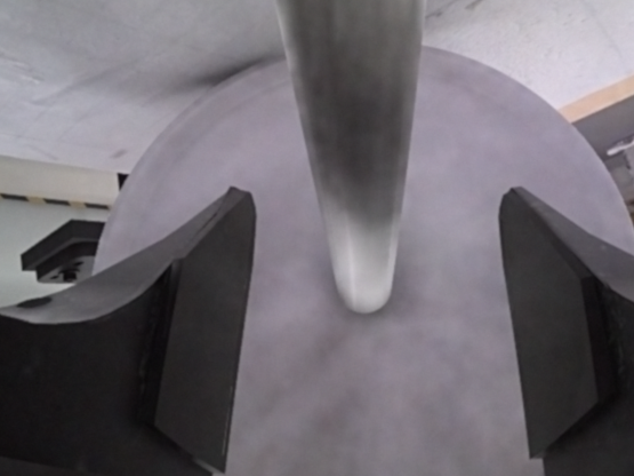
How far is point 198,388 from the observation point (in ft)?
0.35

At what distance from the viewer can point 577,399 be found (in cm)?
9.0

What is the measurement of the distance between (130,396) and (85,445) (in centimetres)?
1.5

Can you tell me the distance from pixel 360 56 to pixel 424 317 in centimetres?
15.1

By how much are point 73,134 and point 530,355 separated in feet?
0.75

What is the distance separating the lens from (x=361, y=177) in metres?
0.10

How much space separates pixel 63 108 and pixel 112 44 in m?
0.05

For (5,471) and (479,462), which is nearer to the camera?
(5,471)

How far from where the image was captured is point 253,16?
214 millimetres

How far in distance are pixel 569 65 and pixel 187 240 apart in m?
0.29

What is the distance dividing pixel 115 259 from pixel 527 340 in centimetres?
15.9

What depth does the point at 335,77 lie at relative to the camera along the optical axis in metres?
0.07

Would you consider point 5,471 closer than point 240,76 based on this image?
Yes

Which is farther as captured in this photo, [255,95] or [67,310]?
[255,95]

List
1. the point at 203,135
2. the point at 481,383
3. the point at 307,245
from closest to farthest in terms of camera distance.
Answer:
the point at 481,383
the point at 307,245
the point at 203,135

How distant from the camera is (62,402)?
0.207 feet

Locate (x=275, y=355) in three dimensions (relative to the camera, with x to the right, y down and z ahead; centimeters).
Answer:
(-1.4, 4.1, 20.8)

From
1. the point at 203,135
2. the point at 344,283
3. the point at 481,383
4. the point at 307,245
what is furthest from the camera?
the point at 203,135

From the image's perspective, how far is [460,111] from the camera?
0.23 meters

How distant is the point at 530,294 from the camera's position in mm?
120

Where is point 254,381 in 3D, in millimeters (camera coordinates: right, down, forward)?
(-22, 50, 206)

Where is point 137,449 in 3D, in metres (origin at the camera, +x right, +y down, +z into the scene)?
(-0.027, 0.032, 0.085)

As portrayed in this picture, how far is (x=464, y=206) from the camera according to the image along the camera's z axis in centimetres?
21.8
